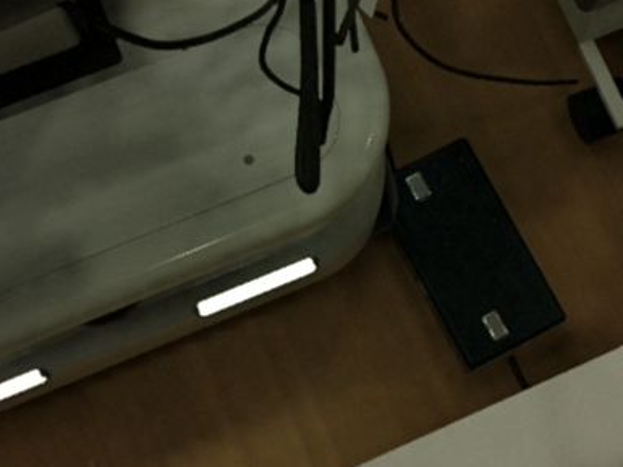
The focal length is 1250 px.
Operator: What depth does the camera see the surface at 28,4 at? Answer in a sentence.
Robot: I'd say 0.5 m.
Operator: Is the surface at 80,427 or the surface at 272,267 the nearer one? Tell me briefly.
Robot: The surface at 272,267.
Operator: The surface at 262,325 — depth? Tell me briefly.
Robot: Close to 1.3 m.
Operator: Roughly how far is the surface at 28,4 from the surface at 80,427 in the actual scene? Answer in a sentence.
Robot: That's roughly 0.8 m.
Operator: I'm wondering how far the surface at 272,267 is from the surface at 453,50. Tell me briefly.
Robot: Roughly 0.4 m in a straight line.
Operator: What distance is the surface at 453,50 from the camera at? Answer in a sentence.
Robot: It's roughly 1.3 m from the lens.
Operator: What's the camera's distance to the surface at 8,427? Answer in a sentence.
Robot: Its depth is about 1.2 m.
